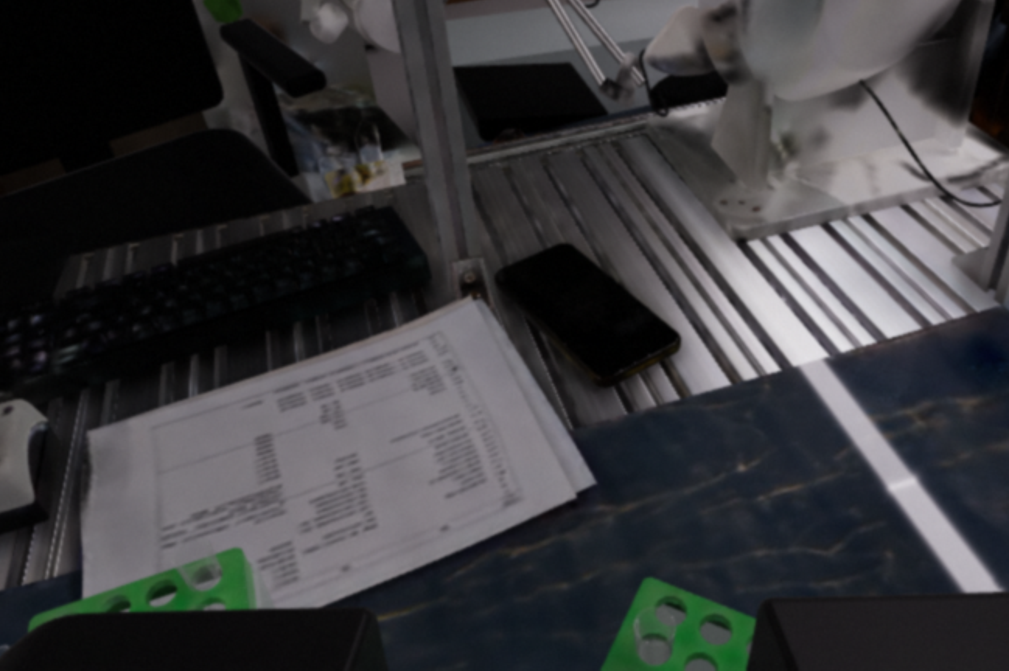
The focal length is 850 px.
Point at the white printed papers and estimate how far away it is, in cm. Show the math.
Pixel: (331, 441)
Opposite edges: (82, 562), (544, 396)
Size in the image = √((544 - 82)² + (562 - 396)²) = 491 px
Actual size ≈ 30.1 cm
Distance from the camera = focal length × actual size / size in the image = 850 × 30.1 / 491 = 52.1 cm
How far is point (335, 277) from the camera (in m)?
0.69
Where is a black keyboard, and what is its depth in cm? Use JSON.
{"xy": [210, 289], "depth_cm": 68.6}
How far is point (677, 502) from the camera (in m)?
0.53
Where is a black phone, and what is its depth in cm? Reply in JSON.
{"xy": [552, 283], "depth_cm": 69.0}
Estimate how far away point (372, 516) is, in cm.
52.6
